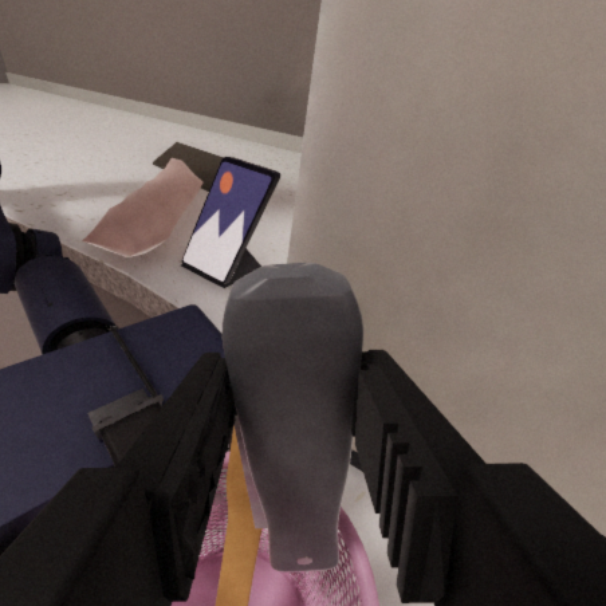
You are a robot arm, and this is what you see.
* **the pink slab at (158, 209) camera depth:** 42.4cm.
* **the spot at pixel (32, 406) to the spot at pixel (577, 287) depth separation:** 3.4cm.
* **the spot at pixel (565, 27) depth:** 9.3cm.
* **distance from camera to the spot at pixel (590, 381):** 12.2cm.
